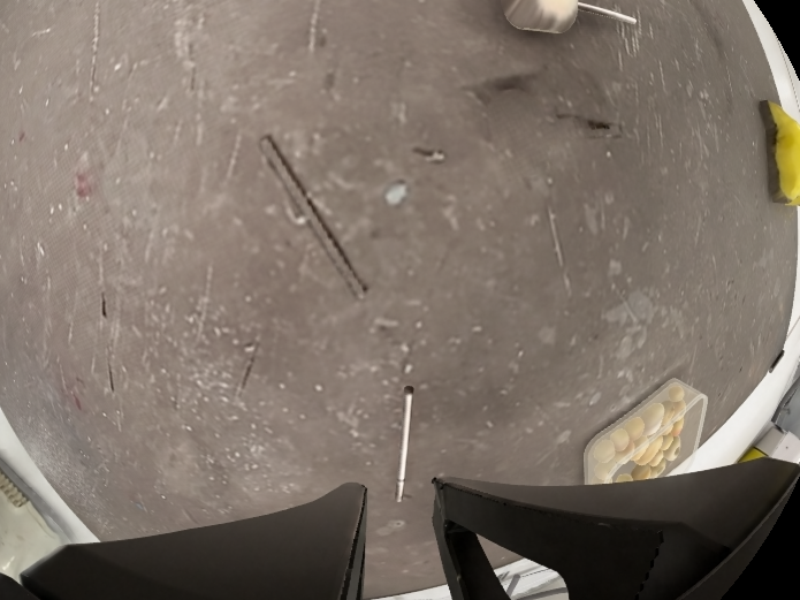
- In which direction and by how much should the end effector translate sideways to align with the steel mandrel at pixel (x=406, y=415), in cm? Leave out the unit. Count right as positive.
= 0.3
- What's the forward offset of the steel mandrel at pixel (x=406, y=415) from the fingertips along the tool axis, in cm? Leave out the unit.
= 1.2
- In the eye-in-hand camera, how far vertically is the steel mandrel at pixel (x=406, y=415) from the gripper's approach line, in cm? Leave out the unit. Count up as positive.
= 2.1
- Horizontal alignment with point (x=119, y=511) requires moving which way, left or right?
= left
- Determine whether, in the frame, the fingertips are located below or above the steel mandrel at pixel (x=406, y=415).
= below
